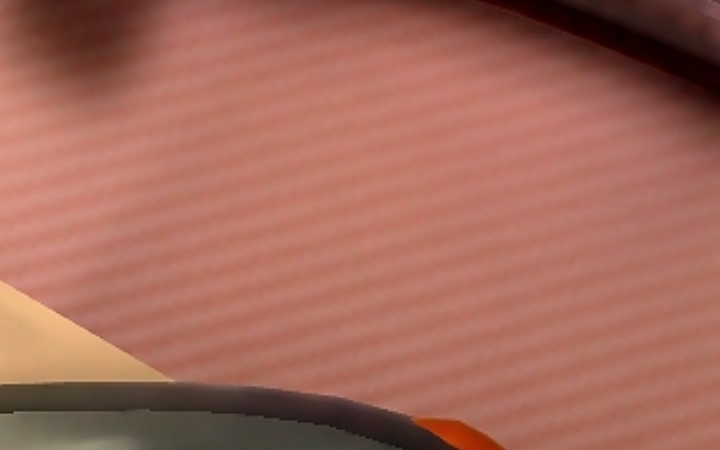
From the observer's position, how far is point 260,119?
0.811 m

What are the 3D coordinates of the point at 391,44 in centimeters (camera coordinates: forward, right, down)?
(82.4, 0.6, -3.4)

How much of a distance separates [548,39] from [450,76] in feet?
0.069

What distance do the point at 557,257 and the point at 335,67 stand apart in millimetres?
59

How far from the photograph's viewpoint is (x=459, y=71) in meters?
0.821

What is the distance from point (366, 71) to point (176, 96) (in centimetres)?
3.6

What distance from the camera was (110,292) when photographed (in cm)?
78.6

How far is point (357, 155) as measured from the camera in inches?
31.79

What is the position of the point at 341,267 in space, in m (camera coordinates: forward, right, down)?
(0.792, -0.003, 0.008)

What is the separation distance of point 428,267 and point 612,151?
0.044 meters

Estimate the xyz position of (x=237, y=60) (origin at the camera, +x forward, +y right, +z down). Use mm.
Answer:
(820, -23, -31)

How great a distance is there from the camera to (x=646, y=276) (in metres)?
0.795

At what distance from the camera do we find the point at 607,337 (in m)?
0.786

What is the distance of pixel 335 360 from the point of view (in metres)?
0.779

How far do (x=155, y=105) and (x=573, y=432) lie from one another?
0.103 meters

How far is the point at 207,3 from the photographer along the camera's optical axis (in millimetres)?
828

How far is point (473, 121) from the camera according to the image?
81.4 cm

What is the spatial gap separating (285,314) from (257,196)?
27 mm
